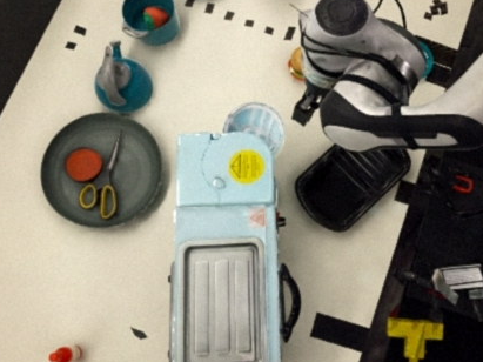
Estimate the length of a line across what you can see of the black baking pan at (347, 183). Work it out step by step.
Physical span: about 15.5 cm
Edges: (327, 150), (377, 203)
Apparent span = sqrt((377 - 327)^2 + (203 - 150)^2) = 73 px
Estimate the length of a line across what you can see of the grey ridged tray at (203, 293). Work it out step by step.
Physical span: about 15.2 cm
Edges: (177, 309), (266, 306)
Apparent span = sqrt((266 - 177)^2 + (309 - 306)^2) = 89 px
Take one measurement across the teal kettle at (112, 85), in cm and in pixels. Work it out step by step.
Physical span: about 11.9 cm
Edges: (98, 99), (139, 62)
Apparent span = sqrt((139 - 98)^2 + (99 - 62)^2) = 55 px
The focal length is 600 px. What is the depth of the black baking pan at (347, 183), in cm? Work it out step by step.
Depth = focal length * physical span / apparent span = 600 * 15.5 / 73 = 127.4 cm
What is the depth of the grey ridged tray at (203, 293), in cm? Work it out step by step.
Depth = focal length * physical span / apparent span = 600 * 15.2 / 89 = 102.5 cm
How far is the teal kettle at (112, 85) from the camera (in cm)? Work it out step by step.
Depth = focal length * physical span / apparent span = 600 * 11.9 / 55 = 129.8 cm
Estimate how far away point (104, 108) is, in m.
1.342
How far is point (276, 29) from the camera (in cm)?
141.0
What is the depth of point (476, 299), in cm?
122.6
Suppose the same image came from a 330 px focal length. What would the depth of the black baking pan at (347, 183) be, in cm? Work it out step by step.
Depth = focal length * physical span / apparent span = 330 * 15.5 / 73 = 70.1 cm
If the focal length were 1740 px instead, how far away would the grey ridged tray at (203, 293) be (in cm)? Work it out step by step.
Depth = focal length * physical span / apparent span = 1740 * 15.2 / 89 = 297.2 cm
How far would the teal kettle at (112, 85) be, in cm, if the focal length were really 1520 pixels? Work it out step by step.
Depth = focal length * physical span / apparent span = 1520 * 11.9 / 55 = 328.9 cm
